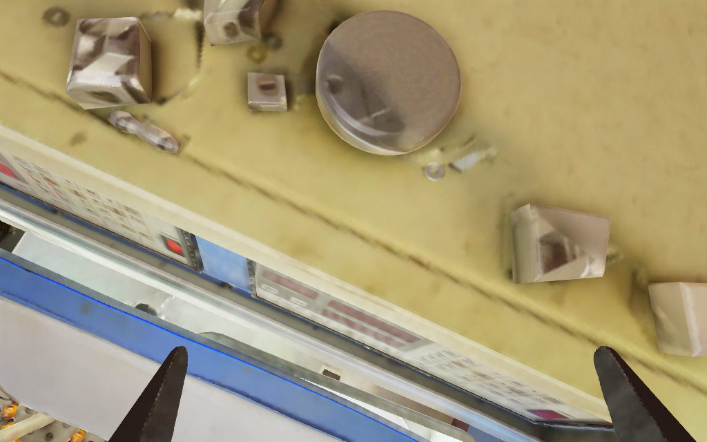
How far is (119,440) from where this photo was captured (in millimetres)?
80

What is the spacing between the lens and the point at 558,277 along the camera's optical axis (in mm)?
195

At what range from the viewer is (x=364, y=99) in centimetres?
19.5

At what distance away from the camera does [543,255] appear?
19.5 centimetres

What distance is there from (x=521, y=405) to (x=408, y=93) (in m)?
0.251

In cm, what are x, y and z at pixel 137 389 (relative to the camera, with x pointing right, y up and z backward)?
(-15.3, -12.0, -29.7)

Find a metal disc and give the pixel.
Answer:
(393,69)

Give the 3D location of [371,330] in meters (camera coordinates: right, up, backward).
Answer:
(0.012, -0.077, -0.295)

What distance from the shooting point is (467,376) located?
303 millimetres

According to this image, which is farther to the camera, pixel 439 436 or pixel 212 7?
pixel 439 436

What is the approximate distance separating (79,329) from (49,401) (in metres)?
0.068

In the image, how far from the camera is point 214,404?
29.6 centimetres

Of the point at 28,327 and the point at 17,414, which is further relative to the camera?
the point at 17,414

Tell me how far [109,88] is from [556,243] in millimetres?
216

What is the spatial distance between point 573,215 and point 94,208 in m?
0.298

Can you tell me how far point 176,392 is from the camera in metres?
0.097

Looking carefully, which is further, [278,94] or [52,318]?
[52,318]

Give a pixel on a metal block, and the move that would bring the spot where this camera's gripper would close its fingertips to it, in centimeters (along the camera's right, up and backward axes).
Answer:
(93,79), offset (-12.3, 8.5, -7.2)

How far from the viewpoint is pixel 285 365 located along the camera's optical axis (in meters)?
0.341
